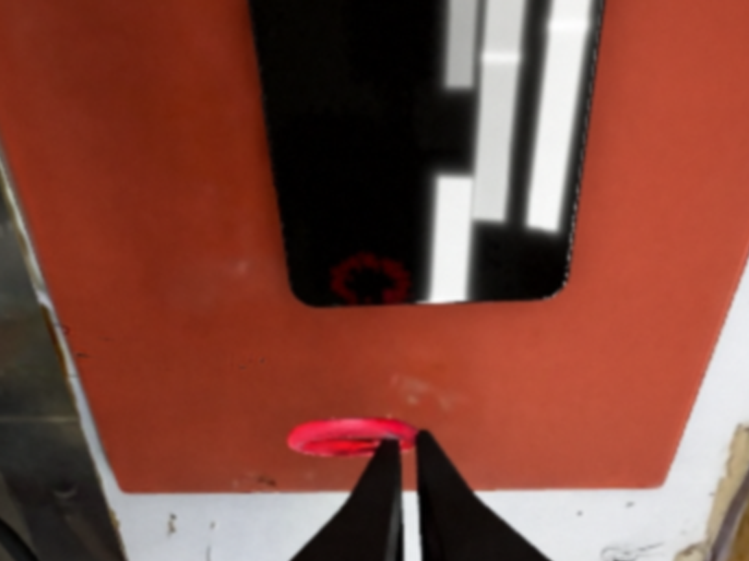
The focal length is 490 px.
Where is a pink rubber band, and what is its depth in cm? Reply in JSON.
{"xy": [324, 446], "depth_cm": 10.9}
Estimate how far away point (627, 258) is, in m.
0.15
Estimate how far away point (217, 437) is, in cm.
17.4
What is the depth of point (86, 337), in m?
0.15
